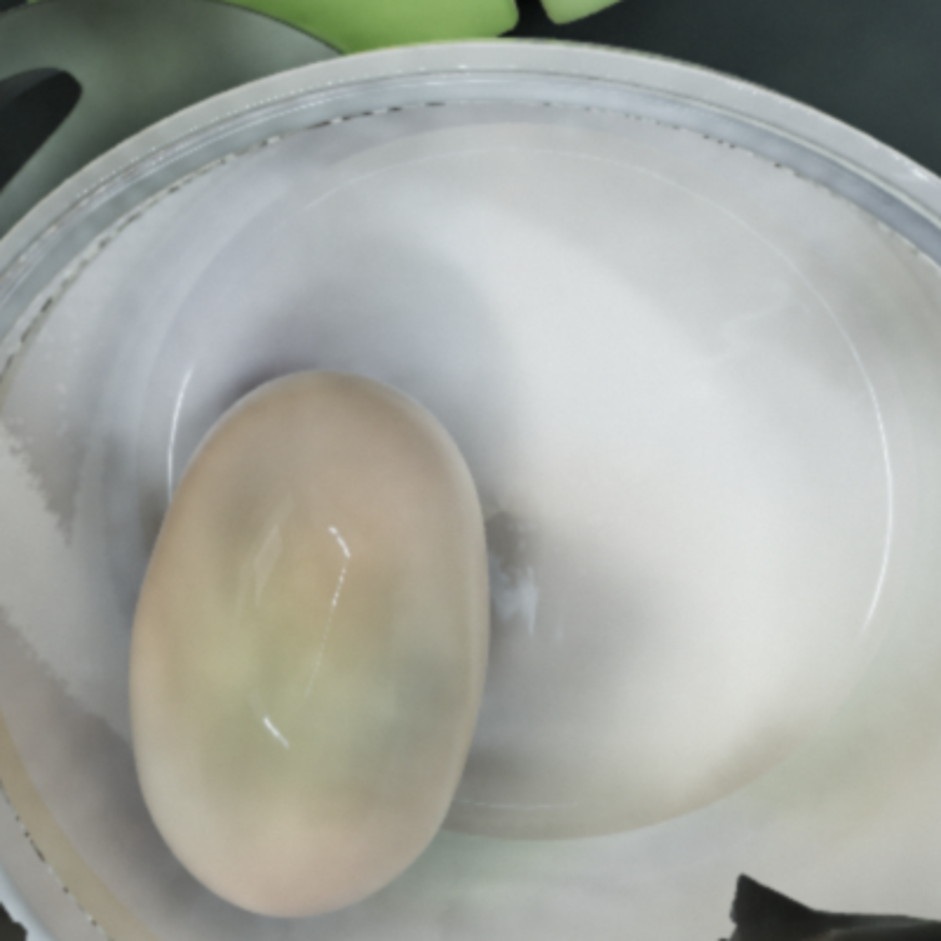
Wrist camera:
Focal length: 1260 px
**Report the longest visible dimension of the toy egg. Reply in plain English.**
It's 5.9 centimetres long.

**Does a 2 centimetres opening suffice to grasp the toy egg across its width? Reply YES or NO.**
NO.

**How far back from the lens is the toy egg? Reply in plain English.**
Its depth is about 12.6 centimetres.

